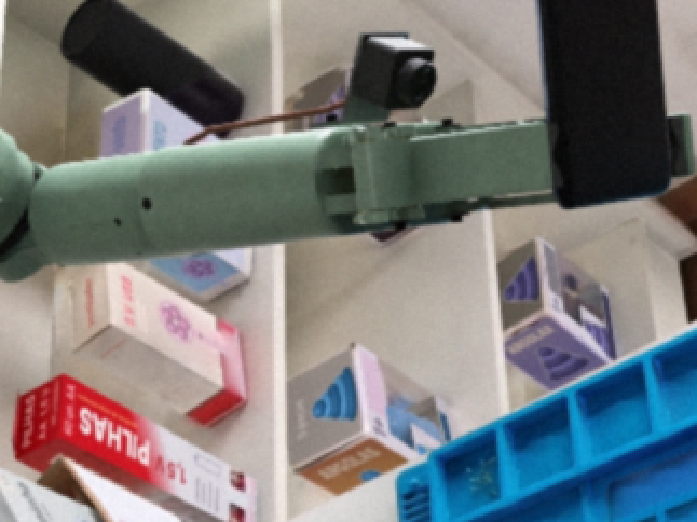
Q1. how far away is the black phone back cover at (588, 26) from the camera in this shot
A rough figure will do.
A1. 67 centimetres

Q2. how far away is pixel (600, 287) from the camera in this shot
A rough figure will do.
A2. 240 centimetres

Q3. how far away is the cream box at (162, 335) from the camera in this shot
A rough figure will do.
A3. 162 centimetres

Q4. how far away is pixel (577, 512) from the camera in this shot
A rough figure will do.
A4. 106 centimetres

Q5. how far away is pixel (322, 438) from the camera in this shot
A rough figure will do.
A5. 187 centimetres

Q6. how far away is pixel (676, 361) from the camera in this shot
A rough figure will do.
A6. 106 centimetres

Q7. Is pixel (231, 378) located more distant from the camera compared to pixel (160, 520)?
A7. Yes

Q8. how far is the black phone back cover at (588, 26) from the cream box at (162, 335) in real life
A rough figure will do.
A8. 99 centimetres

